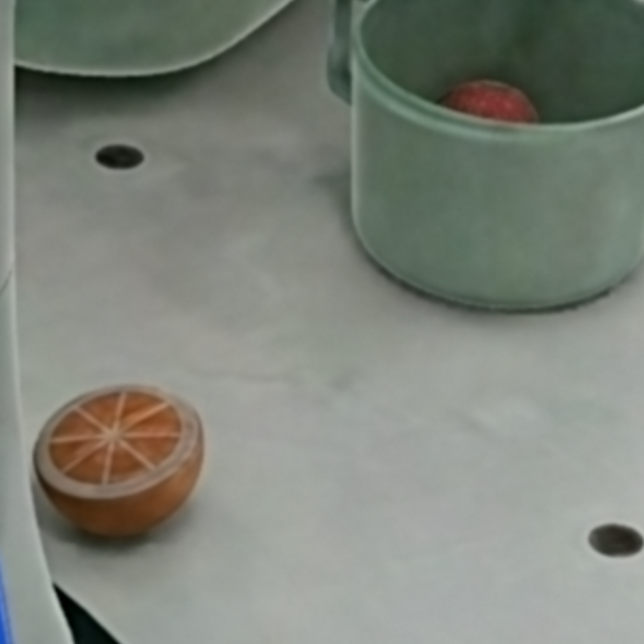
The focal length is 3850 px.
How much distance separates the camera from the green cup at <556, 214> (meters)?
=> approx. 1.4 m
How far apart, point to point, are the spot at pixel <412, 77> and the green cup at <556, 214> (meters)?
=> approx. 0.1 m
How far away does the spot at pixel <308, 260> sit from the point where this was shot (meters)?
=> approx. 1.5 m
